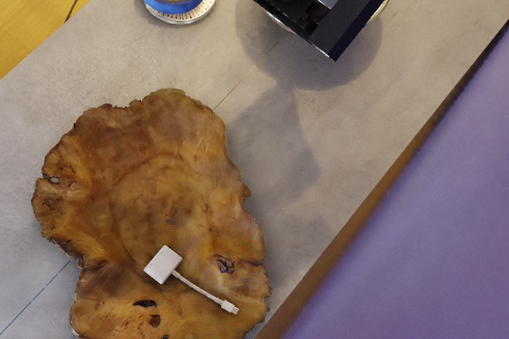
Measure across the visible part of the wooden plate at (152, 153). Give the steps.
Physical size ~ 20.7 cm
Opposite edges: (63, 251), (244, 200)
Apparent size = sqrt((244 - 63)**2 + (251 - 200)**2) = 188 px
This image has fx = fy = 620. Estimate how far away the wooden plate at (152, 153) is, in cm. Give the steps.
Distance = focal length * physical size / apparent size = 620 * 20.7 / 188 = 68.3 cm
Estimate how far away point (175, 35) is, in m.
0.826
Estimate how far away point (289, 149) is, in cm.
80.2
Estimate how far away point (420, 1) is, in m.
0.896
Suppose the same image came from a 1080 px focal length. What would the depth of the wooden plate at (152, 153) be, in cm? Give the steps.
Distance = focal length * physical size / apparent size = 1080 * 20.7 / 188 = 118.9 cm
